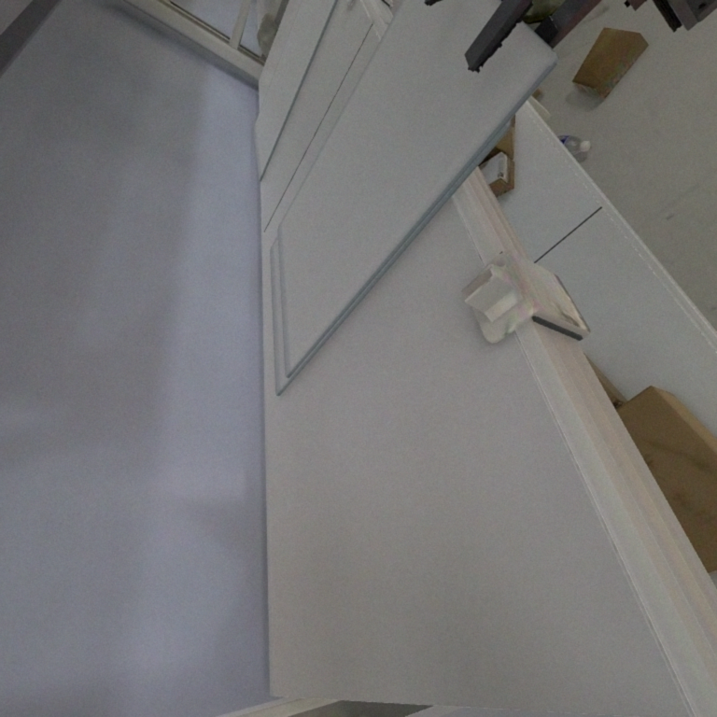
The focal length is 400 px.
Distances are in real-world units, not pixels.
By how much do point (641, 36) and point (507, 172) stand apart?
0.59 metres

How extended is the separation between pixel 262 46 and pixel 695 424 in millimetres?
1419

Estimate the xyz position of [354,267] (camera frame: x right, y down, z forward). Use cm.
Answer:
(-0.4, -9.3, 40.5)

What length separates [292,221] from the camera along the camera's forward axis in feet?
1.97

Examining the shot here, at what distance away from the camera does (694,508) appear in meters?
0.55

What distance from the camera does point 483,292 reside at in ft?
0.78

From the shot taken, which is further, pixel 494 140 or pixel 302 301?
pixel 302 301

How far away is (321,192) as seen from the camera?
525 mm

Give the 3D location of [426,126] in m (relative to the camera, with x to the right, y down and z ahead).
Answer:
(0.059, -0.203, 0.347)

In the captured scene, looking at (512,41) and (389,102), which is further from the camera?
(389,102)

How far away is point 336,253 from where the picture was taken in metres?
0.45

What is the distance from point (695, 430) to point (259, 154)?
3.251 feet

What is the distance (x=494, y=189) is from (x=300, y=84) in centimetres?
57.5

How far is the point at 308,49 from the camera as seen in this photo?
746 millimetres

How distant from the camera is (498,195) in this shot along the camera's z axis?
1.09m

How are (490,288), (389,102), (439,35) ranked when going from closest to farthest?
1. (490,288)
2. (439,35)
3. (389,102)

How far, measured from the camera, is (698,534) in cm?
54.3
